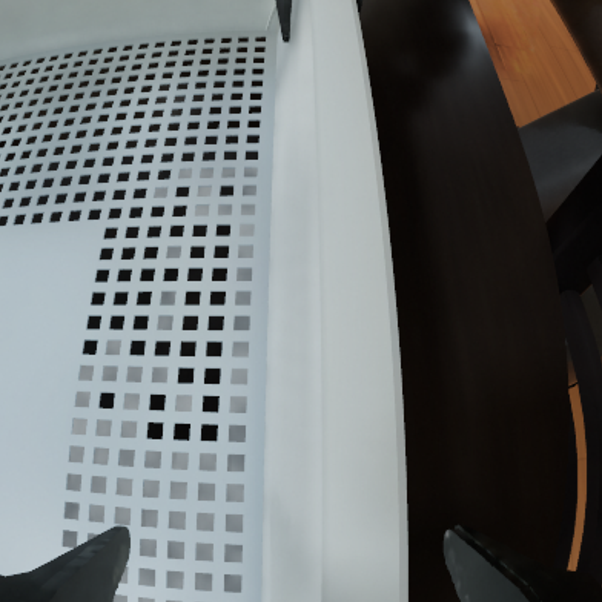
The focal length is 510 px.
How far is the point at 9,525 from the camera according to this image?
0.155 metres

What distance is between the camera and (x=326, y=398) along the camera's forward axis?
11.1 centimetres

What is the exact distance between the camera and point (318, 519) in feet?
0.333

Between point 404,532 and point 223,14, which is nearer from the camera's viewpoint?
point 404,532

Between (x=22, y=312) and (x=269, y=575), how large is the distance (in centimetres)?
14.6

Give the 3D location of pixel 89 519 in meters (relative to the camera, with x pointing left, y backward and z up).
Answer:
(0.076, -0.159, -0.078)

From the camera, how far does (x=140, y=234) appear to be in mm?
211

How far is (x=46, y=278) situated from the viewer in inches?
7.89

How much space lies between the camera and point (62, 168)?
0.748ft

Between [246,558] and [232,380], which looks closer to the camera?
[246,558]

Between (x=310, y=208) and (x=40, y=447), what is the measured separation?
133 mm

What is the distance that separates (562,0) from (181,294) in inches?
19.48

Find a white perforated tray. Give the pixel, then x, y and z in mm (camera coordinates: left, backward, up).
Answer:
(304,307), at (-1, -136, -2)

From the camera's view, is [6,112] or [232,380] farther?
[6,112]

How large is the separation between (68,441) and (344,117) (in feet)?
0.491

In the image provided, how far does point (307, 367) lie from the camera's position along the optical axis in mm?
126

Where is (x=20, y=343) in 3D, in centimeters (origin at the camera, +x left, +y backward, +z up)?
(11.6, -18.7, -1.6)

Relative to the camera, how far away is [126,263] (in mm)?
204
